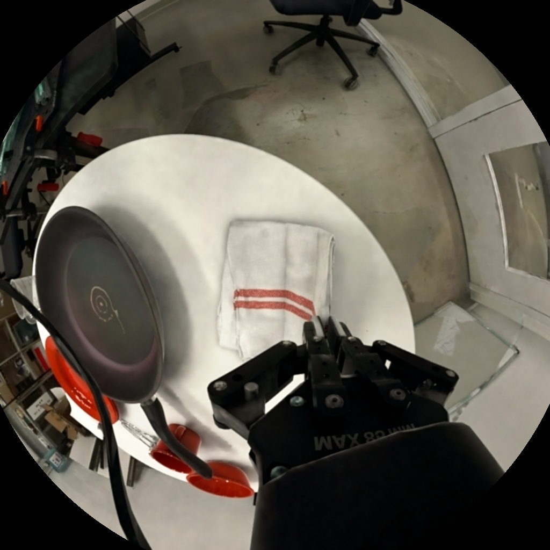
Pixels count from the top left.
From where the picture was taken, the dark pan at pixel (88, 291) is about 0.251 m away.
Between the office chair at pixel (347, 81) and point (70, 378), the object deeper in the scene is the office chair at pixel (347, 81).
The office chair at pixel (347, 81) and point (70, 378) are 1.606 m apart.
